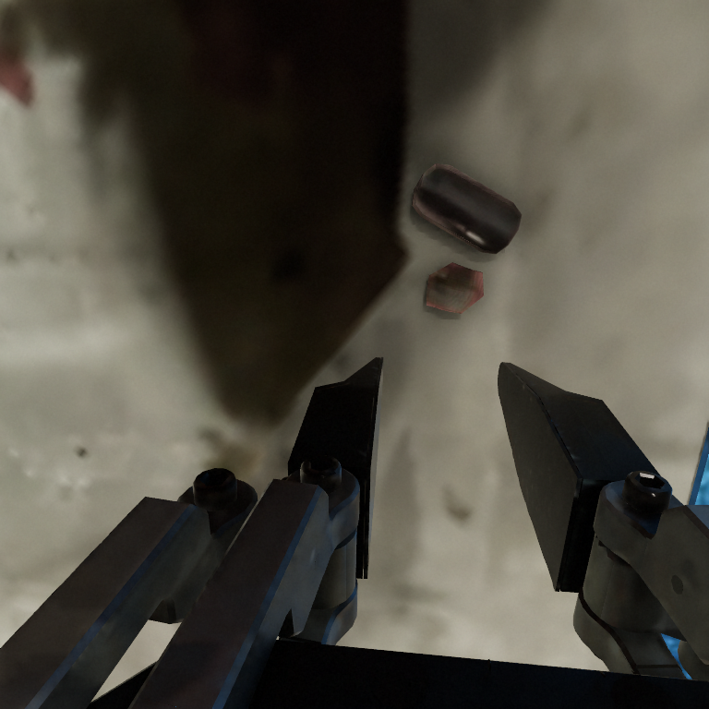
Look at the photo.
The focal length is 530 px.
gripper-frame up/down to the small black cylinder at pixel [462, 213]: Up: 2.9 centimetres.
wrist-cam vertical offset from the gripper's centerline to the point at [498, 207]: Up: 3.1 centimetres.
the point at [498, 207] side relative to gripper (left/right): Right.
the point at [480, 271] alignment move from the gripper axis: Right: 2.1 centimetres, up: 0.6 centimetres.
lens-to-small grey-brown hexagon distance: 21.0 centimetres.
